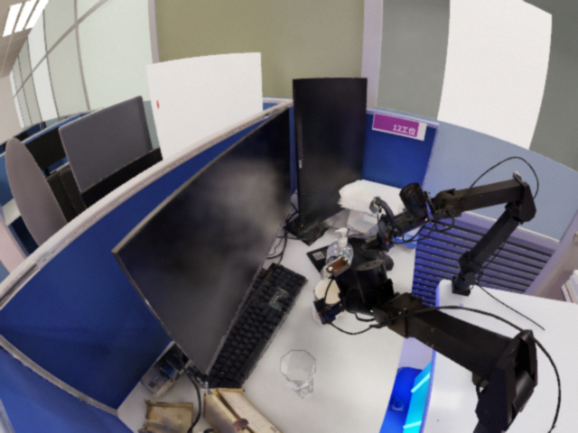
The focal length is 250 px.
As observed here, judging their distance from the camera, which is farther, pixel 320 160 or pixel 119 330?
pixel 320 160

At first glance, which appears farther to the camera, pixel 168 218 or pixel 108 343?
pixel 108 343

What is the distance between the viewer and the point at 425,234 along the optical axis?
1138mm

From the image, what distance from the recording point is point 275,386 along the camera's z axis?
51.6 cm

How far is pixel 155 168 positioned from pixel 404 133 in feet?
2.86

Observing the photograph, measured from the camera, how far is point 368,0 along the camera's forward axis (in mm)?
669

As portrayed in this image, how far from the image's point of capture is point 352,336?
0.63 metres

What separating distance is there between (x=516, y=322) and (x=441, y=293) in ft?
1.09

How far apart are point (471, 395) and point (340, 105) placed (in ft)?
3.26

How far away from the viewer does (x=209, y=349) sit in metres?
0.42

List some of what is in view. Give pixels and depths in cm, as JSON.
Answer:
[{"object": "transparent plastic cup", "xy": [297, 374], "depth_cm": 53.7}, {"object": "black computer monitor", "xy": [213, 235], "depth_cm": 40.0}]

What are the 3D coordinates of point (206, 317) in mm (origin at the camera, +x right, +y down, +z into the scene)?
(-148, 182, 405)

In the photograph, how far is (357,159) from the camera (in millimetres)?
982

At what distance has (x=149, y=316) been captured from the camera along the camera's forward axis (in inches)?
20.02

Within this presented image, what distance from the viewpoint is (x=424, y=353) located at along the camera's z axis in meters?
1.20

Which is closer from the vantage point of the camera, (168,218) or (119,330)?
(168,218)

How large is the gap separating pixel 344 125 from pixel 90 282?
877mm

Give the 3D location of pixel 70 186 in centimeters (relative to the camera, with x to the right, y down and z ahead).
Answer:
(-134.1, -18.6, 111.7)
